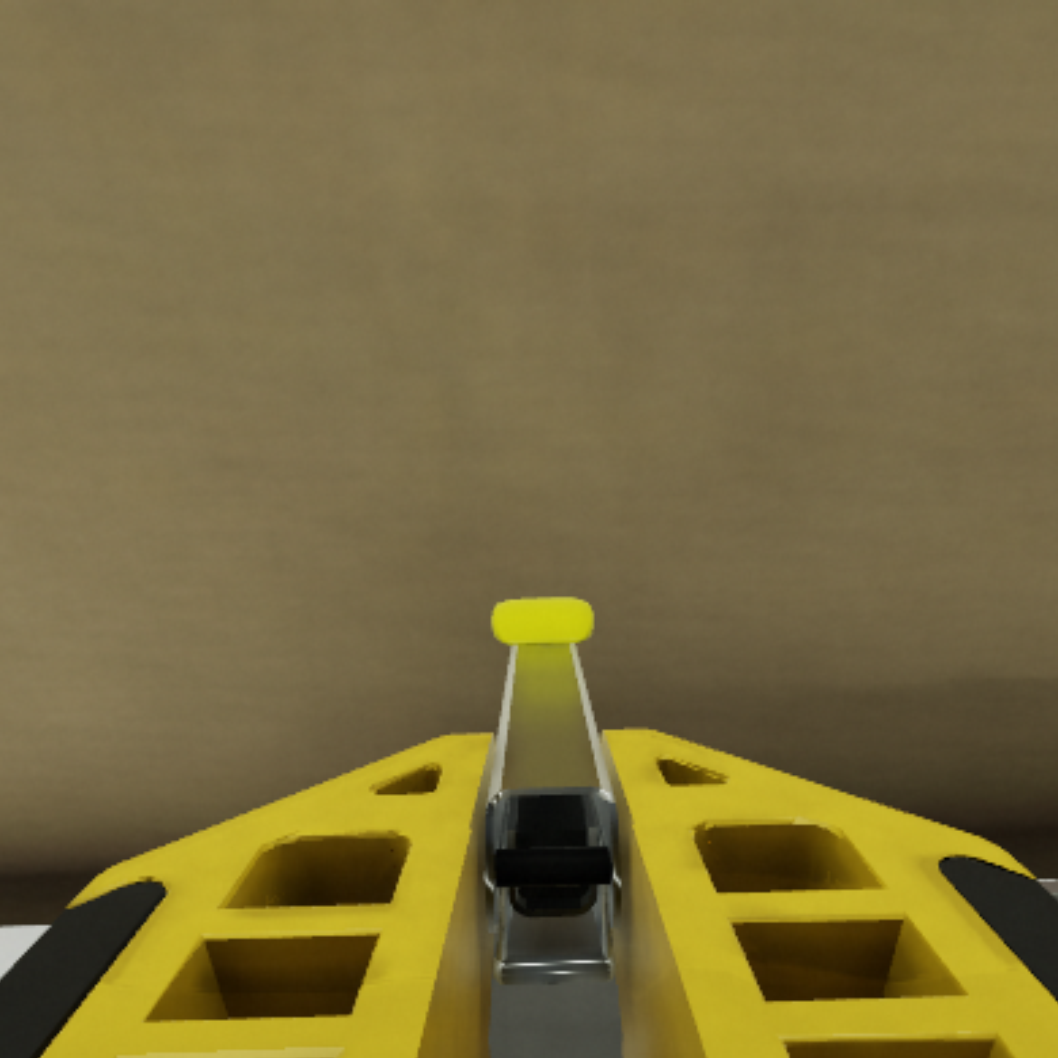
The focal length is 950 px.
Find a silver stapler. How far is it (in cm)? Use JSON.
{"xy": [546, 782], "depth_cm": 7.7}
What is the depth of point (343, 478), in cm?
24.0
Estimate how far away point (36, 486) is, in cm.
23.7
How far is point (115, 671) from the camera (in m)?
0.274
